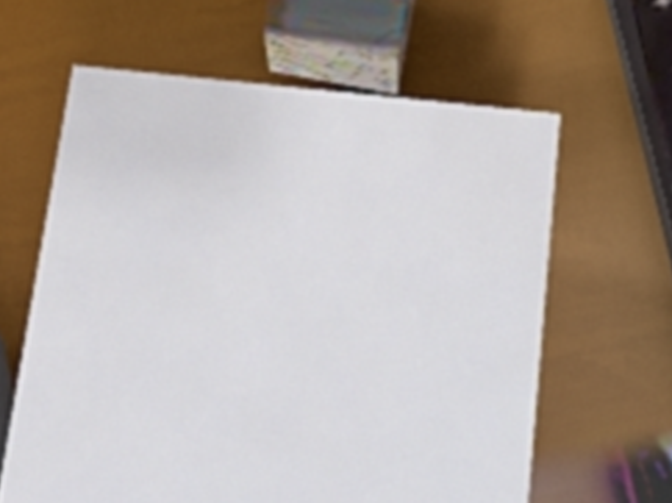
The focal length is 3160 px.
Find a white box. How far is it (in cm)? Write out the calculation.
Location: (284, 423)
Opposite edges: (28, 317), (538, 368)
Size in the image = √((538 - 28)² + (368 - 317)²) = 513 px
Real size ≈ 12.8 cm
Distance = focal length · real size / size in the image = 3160 · 12.8 / 513 = 78.8 cm
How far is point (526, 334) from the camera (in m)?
0.79
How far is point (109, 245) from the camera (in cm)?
79.9
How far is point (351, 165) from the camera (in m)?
0.81
